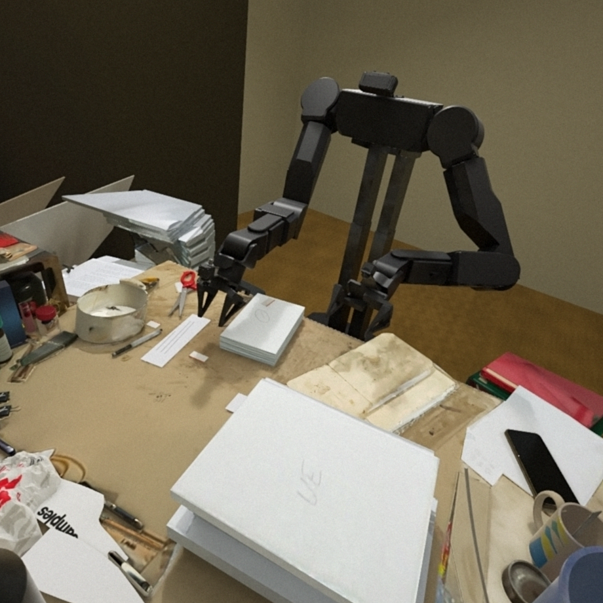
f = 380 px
Estimate depth: the white paper sheet at (583, 456). -> 76.4 centimeters.
Using depth, how far is the white rectangular block at (271, 481) from the spot at (481, 486)? -> 43.0 centimeters.
closer one? the spot at (481, 486) / the white rectangular block at (271, 481) -> The white rectangular block at (271, 481).
I want to know how far the white plastic bag at (19, 496) is from the camera. -> 49.4 centimeters.
